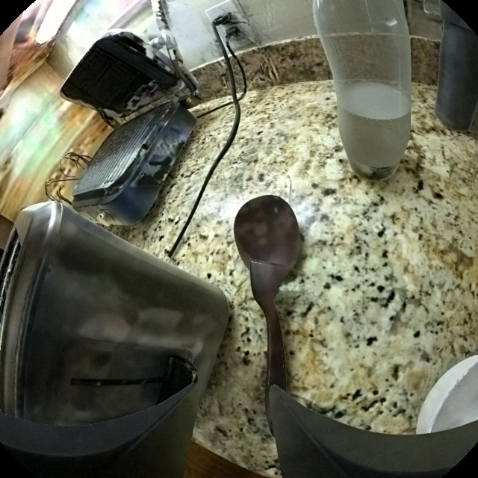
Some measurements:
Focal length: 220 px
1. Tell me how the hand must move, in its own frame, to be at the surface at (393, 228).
Travel 163 mm to the right, 54 mm up and 115 mm forward.
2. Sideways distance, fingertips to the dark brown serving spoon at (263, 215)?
That's 30 mm to the right.
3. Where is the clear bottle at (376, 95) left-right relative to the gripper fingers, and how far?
Best guess: 109 mm to the right.
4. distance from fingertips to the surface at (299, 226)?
Around 181 mm to the surface at (299, 226).
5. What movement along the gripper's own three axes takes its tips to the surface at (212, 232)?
32 mm to the left, 20 mm up and 206 mm forward in the gripper frame.
